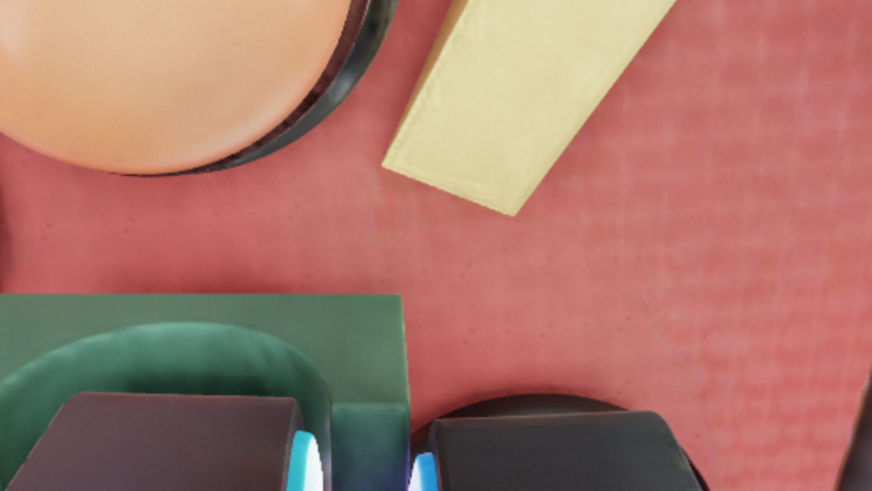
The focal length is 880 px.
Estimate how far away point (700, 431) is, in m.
0.204
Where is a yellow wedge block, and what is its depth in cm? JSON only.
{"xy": [514, 47], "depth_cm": 15.1}
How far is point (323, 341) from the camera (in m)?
0.116
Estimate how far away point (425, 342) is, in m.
0.194
